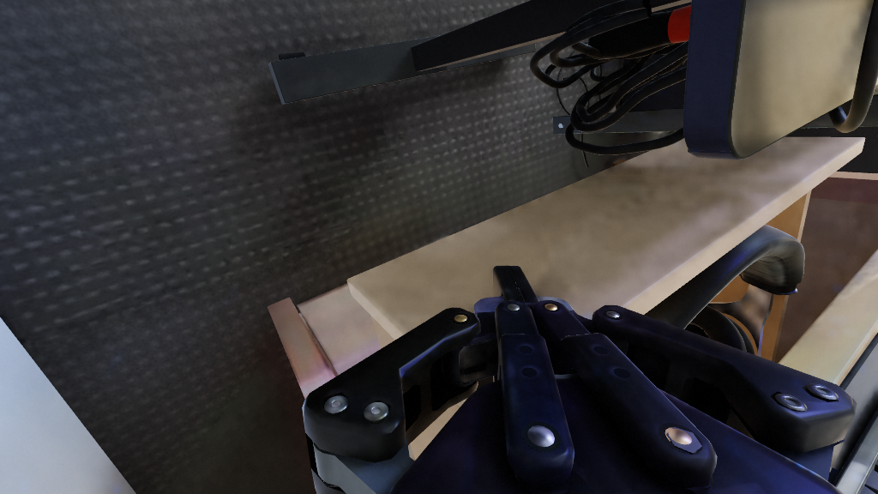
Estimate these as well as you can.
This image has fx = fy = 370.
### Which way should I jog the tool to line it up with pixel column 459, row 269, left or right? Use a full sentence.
Pixel column 459, row 269 is positioned to the gripper's left.

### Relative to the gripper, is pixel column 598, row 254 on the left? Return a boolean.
false

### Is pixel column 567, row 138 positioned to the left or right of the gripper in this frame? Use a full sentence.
In this image, pixel column 567, row 138 sits on the gripper's right.

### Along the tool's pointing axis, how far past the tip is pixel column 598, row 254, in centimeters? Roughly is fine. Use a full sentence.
To be level with pixel column 598, row 254, the gripper must still advance 4 cm.

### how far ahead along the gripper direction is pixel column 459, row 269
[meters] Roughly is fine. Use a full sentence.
Ignoring sideways offset, pixel column 459, row 269 is ahead of the fingertips along the gripper's pointing direction by 0.05 m.

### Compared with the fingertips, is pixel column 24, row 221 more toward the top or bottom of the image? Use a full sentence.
Pixel column 24, row 221 is nearer the top of the image than the fingertips.

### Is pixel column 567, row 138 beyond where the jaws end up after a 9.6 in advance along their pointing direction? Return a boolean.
false

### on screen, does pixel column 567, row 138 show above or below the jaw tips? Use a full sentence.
In the 2D image, pixel column 567, row 138 is above the jaw tips.

